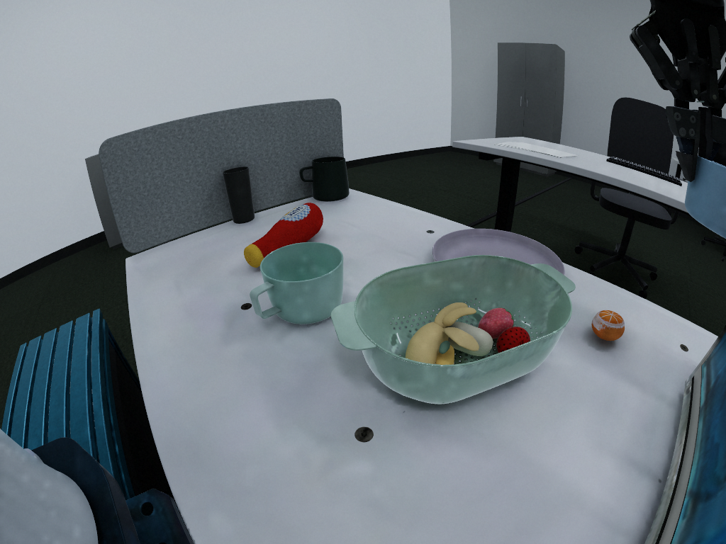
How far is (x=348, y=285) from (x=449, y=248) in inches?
9.55

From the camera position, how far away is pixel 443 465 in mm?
266

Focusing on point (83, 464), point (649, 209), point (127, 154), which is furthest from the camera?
point (649, 209)

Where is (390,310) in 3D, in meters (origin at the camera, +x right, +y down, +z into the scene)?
(0.036, 0.051, 0.420)

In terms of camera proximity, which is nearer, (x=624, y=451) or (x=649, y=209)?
(x=624, y=451)

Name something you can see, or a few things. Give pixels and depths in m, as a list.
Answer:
- green cup (302, 288): 0.421 m
- peeled banana (456, 336): 0.355 m
- toy orange (604, 322): 0.375 m
- black tumbler (245, 211): 0.837 m
- black mug (324, 176): 0.933 m

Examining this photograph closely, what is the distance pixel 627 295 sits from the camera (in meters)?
0.481

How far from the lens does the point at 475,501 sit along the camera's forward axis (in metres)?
0.228

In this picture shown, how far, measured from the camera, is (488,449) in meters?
0.275

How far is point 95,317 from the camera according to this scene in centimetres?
47.6

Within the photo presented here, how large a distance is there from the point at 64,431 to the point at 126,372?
0.286 m

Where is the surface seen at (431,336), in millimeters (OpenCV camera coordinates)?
(81, 76, 371)

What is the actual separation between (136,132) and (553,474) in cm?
100.9

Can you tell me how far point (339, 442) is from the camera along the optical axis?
0.972ft

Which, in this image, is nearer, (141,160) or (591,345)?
(591,345)

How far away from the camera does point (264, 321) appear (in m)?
0.475

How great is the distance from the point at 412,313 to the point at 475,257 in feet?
0.385

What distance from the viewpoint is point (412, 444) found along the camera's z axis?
0.953 feet
